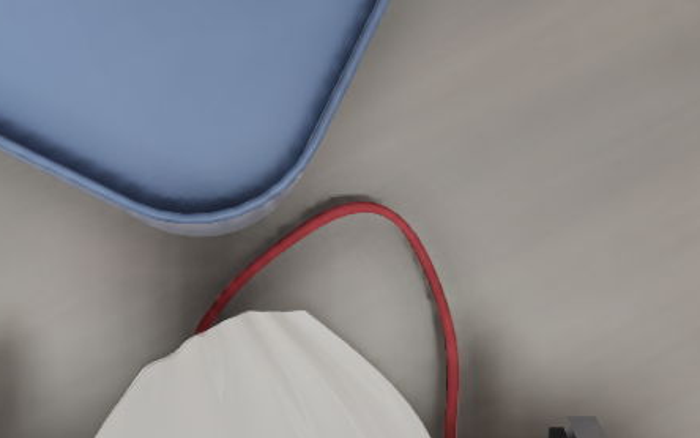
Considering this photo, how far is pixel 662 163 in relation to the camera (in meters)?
0.23

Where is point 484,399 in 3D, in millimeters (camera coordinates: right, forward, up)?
(26, 228, -35)

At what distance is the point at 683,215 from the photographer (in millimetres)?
233

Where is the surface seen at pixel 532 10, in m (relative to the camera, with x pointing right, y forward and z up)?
(0.037, 0.234, 0.042)

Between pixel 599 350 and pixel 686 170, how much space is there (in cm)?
4.0

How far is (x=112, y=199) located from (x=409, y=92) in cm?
6.7

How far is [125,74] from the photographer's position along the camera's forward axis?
0.22m

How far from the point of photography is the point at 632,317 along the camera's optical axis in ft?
0.76

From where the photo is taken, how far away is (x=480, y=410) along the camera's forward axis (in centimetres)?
22.8

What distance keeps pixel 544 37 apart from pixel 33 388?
12.4 centimetres

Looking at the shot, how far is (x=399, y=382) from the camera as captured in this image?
0.23 m

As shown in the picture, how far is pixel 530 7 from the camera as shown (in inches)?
9.20

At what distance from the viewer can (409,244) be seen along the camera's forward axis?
229mm

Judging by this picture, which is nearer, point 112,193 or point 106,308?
point 112,193

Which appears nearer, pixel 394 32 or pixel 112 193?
pixel 112 193

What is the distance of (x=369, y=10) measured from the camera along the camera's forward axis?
0.747ft

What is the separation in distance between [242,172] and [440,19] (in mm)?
51

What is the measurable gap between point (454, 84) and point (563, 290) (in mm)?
46

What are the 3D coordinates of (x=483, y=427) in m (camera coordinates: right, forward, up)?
(0.026, 0.227, -0.041)

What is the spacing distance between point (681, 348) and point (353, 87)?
0.08 m
